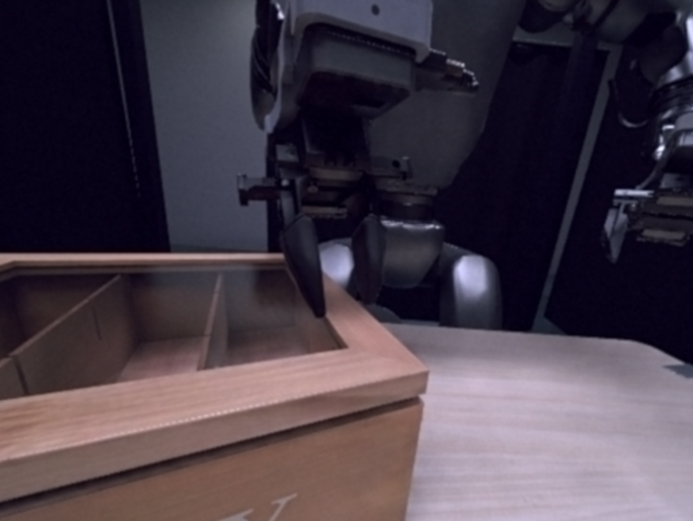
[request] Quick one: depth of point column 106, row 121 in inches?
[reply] 61.5 inches
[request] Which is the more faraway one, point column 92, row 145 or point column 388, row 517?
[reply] point column 92, row 145
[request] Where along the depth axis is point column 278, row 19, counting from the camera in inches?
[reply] 7.0 inches
